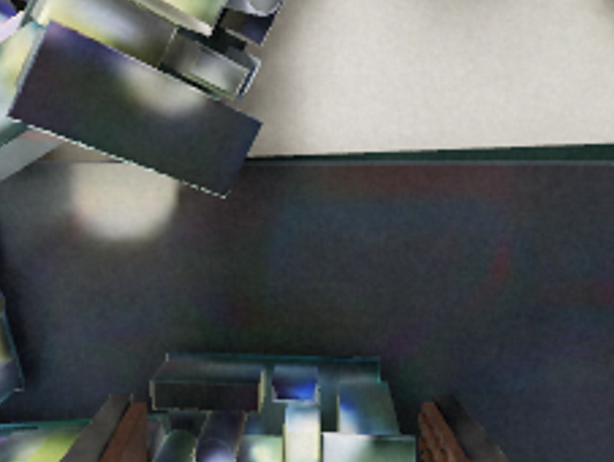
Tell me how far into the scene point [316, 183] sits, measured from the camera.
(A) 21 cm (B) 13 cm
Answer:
B
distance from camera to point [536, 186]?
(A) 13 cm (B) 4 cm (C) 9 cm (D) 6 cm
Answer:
A
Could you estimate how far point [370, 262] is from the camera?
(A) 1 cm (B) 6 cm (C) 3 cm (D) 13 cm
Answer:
D
